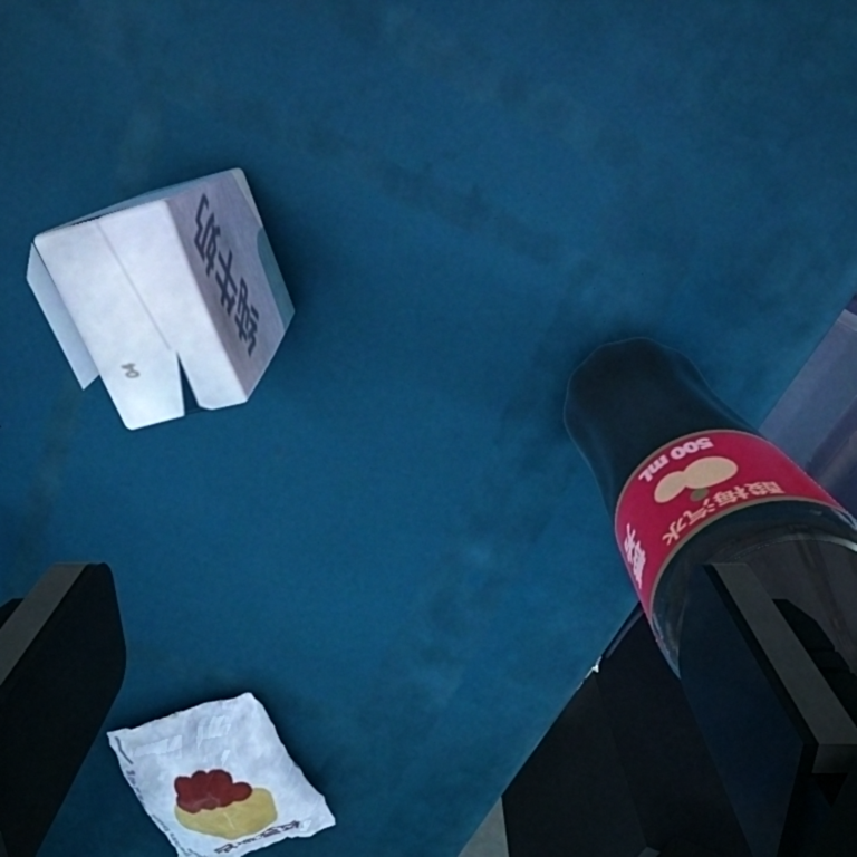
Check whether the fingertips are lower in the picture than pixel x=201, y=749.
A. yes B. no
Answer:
B.
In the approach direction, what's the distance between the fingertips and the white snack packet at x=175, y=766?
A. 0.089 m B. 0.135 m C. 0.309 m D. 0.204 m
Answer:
D.
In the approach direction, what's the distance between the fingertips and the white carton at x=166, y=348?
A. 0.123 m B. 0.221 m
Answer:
A.
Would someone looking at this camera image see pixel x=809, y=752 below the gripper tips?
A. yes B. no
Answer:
A.
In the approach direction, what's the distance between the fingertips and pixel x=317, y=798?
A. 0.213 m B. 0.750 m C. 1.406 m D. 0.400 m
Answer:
A.
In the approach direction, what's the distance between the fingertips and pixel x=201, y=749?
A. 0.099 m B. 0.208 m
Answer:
B.
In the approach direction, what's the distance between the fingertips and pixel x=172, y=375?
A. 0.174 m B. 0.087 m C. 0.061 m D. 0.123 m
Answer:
D.
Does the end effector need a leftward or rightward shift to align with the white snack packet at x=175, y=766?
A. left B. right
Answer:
A.
